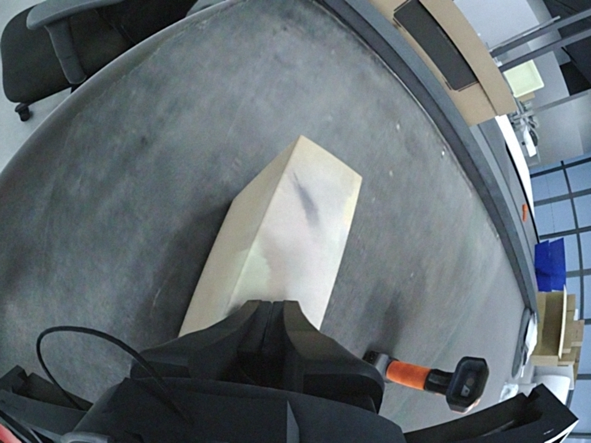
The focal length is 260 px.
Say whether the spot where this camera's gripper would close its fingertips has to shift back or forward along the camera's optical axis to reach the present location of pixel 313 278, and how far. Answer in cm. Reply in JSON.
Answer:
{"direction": "forward", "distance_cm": 2.2}

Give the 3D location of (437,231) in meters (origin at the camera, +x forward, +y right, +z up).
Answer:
(0.493, 0.300, -0.022)

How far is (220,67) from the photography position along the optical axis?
11.61 inches

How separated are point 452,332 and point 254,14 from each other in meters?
0.760

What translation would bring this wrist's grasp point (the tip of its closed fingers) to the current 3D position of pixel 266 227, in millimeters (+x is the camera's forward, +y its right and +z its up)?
(15, -4, 43)

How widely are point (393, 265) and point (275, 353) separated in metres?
0.368

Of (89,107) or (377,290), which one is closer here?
(89,107)

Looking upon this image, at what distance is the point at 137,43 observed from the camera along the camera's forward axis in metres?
0.562

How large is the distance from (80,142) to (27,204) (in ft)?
0.282

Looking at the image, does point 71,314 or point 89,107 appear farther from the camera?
point 89,107

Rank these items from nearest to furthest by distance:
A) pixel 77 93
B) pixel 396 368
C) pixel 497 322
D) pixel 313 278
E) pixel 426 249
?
pixel 313 278 < pixel 77 93 < pixel 396 368 < pixel 426 249 < pixel 497 322

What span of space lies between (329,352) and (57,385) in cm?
5.8

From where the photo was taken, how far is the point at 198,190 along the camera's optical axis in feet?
0.854

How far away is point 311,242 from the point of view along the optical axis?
139 millimetres

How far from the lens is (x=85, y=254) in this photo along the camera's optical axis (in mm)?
189

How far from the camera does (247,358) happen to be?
70 mm

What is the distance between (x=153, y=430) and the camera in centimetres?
1.6

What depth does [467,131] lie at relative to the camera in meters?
0.545

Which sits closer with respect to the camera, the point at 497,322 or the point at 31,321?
the point at 31,321

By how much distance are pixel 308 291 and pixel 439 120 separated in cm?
64.6

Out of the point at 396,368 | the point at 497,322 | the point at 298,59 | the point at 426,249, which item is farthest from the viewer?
the point at 497,322

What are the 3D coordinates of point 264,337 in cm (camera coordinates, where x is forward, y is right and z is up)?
(8.1, -1.0, -3.9)

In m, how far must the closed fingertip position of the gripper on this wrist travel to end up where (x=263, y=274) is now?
0.023

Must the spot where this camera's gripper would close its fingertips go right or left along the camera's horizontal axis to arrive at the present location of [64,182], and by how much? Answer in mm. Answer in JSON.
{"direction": "left", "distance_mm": 219}

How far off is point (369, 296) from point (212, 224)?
0.243 meters

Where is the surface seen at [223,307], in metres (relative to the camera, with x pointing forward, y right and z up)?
(0.117, -0.034, -0.041)

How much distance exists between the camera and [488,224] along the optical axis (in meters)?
0.706
